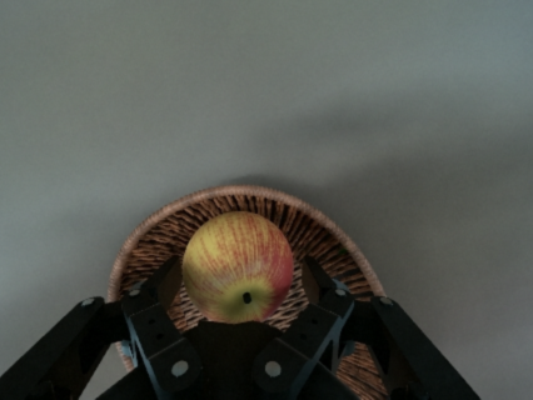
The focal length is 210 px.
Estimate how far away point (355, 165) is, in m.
0.17
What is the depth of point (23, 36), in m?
0.15
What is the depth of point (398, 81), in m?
0.16
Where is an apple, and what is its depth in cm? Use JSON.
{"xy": [253, 269], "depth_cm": 10.8}
